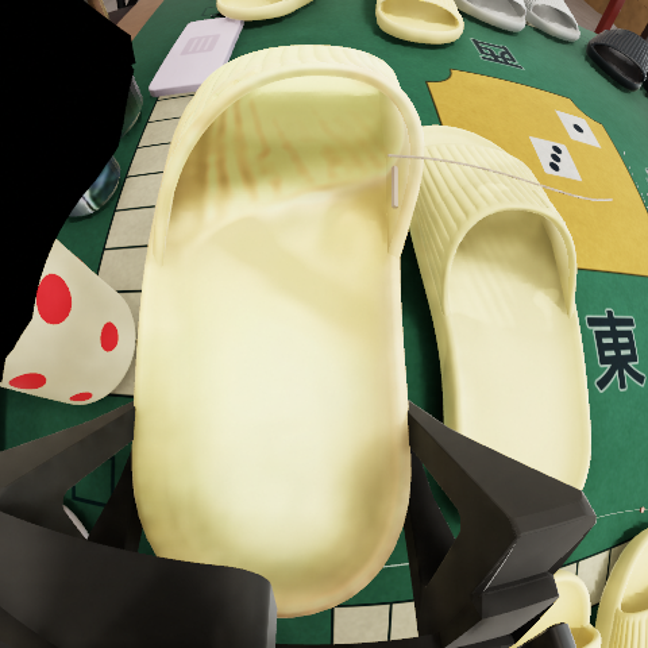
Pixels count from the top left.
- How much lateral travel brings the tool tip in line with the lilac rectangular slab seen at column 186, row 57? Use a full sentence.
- The arm's lateral step to align the jaws with the lilac rectangular slab seen at column 186, row 57 is 0.109 meters left.
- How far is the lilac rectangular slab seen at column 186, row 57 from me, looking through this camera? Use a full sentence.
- In camera coordinates, the lilac rectangular slab seen at column 186, row 57 has a depth of 0.274 meters.
